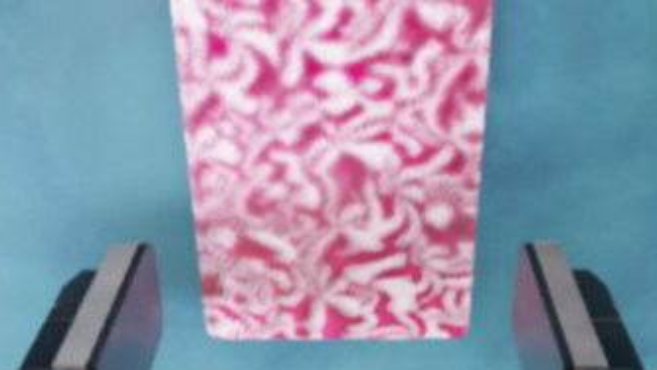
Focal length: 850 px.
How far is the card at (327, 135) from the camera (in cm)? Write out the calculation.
Actual span ≈ 5.6 cm
Edge pixels: (184, 135), (482, 135)
Apparent span = 482 - 184 = 298 px
Distance from the camera = focal length · actual span / apparent span = 850 · 5.6 / 298 = 16.0 cm
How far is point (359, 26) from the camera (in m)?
0.149
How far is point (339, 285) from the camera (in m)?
0.176
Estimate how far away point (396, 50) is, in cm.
15.1
